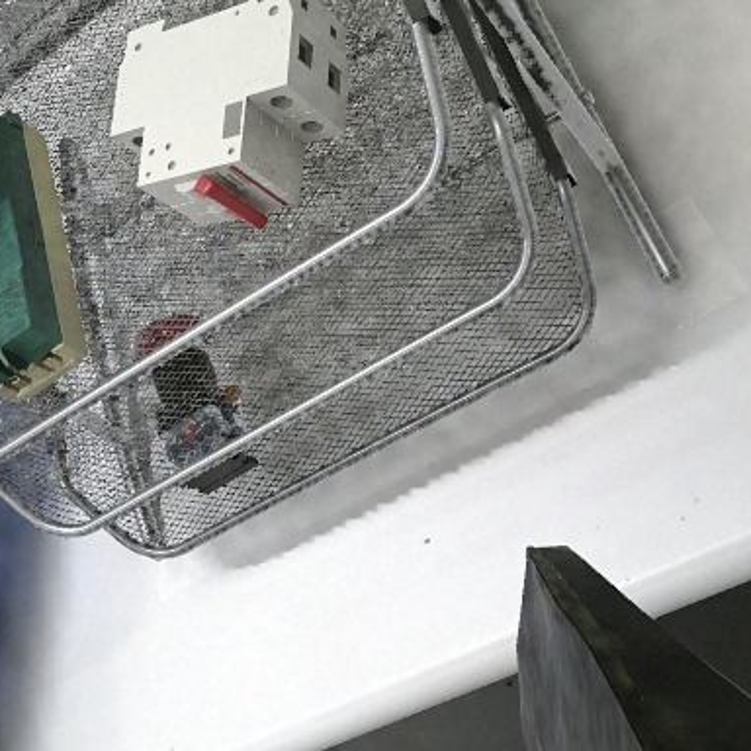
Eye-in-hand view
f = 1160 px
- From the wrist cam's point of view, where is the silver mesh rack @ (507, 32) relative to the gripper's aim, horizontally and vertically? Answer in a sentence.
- Pointing the fingers straight at the silver mesh rack @ (507, 32) calls for a shift of 10.5 cm right and 1.9 cm up.
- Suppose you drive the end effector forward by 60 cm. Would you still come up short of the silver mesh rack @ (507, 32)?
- no
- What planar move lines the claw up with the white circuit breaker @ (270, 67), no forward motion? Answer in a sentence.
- You point straight at the white circuit breaker @ (270, 67) after moving 1.4 cm right and 1.6 cm up.
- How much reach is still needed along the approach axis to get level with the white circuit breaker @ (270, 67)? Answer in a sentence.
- In the gripper's forward direction, the gap from the tips to the white circuit breaker @ (270, 67) measures 28.1 cm.
